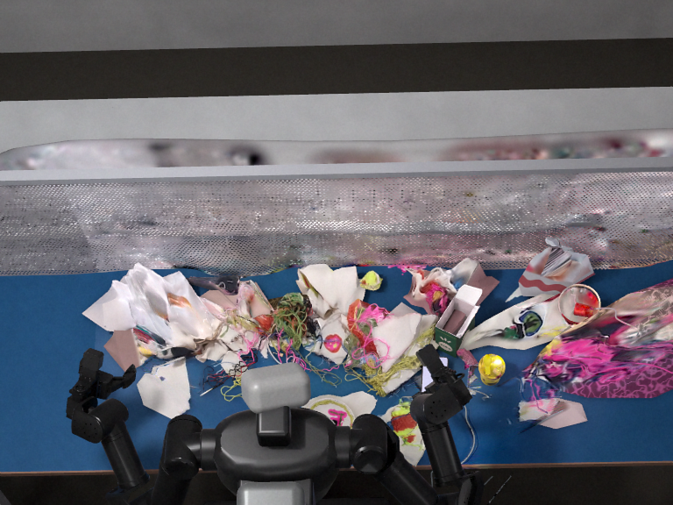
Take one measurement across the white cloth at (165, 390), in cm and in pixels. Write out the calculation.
Physical size ≈ 14.1 cm
Edge pixels: (142, 399), (189, 383)
Size in pixels = √((189 - 142)² + (399 - 383)²) = 50 px
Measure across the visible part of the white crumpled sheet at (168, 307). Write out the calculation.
Physical size ≈ 32.8 cm
Edge pixels: (108, 290), (213, 321)
Size in pixels = √((213 - 108)² + (321 - 290)²) = 109 px
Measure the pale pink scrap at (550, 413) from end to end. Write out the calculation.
Physical size ≈ 18.7 cm
Edge pixels: (518, 413), (585, 413)
Size in pixels = 585 - 518 = 67 px
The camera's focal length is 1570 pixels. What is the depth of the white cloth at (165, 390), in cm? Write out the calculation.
Depth = focal length · physical size / size in pixels = 1570 · 14.1 / 50 = 442.7 cm
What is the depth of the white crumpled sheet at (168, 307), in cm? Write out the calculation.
Depth = focal length · physical size / size in pixels = 1570 · 32.8 / 109 = 472.4 cm
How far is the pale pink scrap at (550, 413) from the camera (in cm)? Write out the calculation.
Depth = focal length · physical size / size in pixels = 1570 · 18.7 / 67 = 438.2 cm
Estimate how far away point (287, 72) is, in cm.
582.4
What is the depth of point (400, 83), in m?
5.789
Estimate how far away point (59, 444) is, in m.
4.440
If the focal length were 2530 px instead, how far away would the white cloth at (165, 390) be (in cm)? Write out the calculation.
Depth = focal length · physical size / size in pixels = 2530 · 14.1 / 50 = 713.5 cm
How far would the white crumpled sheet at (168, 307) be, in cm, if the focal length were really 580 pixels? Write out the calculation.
Depth = focal length · physical size / size in pixels = 580 · 32.8 / 109 = 174.5 cm
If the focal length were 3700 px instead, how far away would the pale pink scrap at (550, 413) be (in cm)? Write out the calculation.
Depth = focal length · physical size / size in pixels = 3700 · 18.7 / 67 = 1032.7 cm
